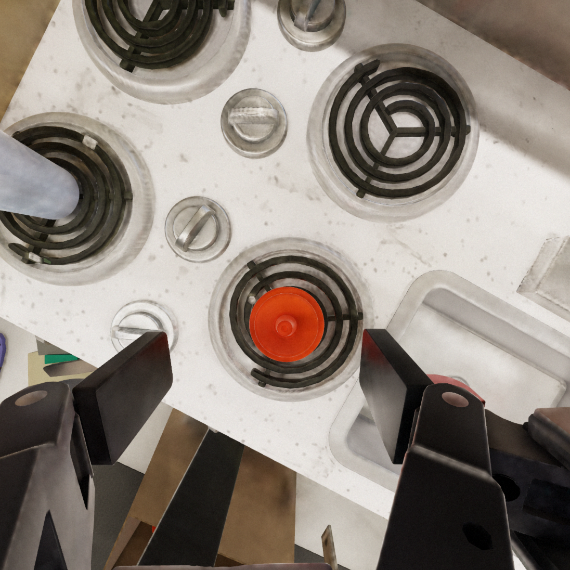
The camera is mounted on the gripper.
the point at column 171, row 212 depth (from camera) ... 22.2cm
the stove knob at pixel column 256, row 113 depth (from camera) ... 20.6cm
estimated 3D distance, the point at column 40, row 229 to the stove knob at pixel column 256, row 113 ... 18.2cm
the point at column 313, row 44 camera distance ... 21.8cm
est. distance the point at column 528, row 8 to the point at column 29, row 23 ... 35.9cm
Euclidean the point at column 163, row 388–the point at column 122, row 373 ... 2.5cm
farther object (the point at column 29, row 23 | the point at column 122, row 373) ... the point at column 29, row 23
